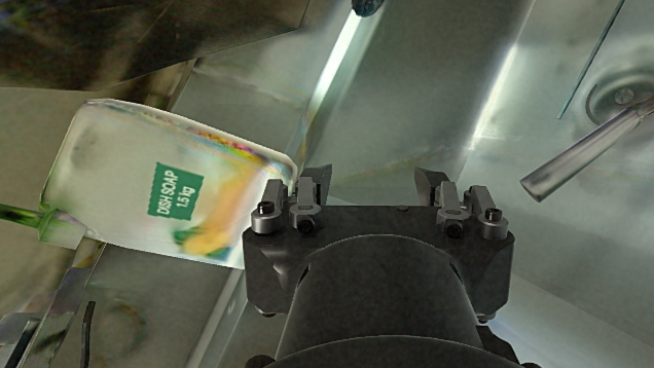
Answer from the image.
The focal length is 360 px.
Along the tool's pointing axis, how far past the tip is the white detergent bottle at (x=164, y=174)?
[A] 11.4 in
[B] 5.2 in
B
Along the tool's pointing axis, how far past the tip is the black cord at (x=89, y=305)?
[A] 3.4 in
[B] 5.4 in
B
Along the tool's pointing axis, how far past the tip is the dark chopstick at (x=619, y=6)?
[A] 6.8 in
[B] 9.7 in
B
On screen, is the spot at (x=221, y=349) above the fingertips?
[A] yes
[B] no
B
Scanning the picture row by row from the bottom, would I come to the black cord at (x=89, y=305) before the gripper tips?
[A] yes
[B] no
A
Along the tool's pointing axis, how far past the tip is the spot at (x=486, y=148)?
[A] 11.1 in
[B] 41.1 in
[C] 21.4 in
A
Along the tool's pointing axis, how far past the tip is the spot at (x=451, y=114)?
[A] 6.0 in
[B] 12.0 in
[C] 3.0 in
B
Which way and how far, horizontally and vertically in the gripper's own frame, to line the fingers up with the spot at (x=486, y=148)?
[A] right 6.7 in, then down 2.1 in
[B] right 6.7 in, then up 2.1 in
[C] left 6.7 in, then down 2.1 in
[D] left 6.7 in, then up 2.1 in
A
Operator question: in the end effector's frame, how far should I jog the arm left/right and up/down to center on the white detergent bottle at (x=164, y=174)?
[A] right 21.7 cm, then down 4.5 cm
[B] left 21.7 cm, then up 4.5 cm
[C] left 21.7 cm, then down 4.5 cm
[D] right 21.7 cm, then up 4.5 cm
C
